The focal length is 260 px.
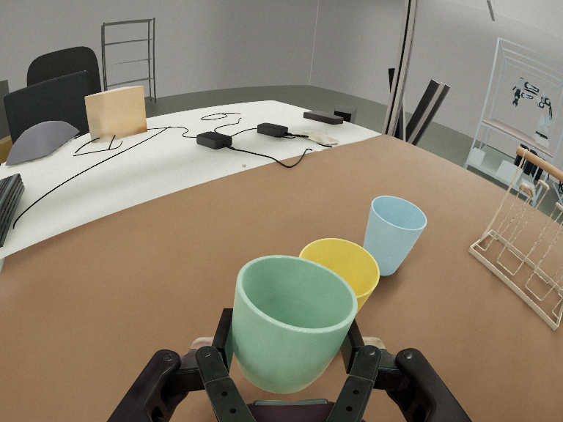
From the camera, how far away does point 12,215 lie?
0.335 m

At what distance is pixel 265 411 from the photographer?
0.079m

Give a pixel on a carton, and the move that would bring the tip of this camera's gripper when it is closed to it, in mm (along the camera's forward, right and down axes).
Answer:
(102, 115), offset (472, -551, -362)

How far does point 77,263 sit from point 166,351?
28.7 centimetres

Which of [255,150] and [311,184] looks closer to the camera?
[311,184]

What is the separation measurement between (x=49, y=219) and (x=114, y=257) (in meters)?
0.222

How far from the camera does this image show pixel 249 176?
20.54 inches

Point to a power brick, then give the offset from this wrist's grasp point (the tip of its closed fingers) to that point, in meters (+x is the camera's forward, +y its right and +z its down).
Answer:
(218, 139), offset (0.479, -0.164, -0.251)

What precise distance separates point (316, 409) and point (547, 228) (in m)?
0.837

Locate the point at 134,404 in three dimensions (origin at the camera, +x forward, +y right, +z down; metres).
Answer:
(0.071, -0.058, 0.077)

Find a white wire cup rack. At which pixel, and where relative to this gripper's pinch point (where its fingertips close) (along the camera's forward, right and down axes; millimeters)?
(522,152), offset (128, 387, -163)

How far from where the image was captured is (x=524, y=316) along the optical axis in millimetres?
248

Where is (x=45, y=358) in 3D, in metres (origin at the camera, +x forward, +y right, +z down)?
(0.161, -0.250, 0.156)

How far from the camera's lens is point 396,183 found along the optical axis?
561 millimetres

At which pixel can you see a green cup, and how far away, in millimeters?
(301,301), 167 millimeters

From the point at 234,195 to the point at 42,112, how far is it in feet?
3.798

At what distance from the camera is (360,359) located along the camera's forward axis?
104 mm

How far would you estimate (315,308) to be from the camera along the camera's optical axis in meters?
0.162

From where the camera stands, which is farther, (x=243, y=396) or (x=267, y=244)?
(x=267, y=244)

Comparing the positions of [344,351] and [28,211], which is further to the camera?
[28,211]

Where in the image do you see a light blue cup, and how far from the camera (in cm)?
[391,240], 27.9 cm

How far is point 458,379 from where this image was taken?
191mm
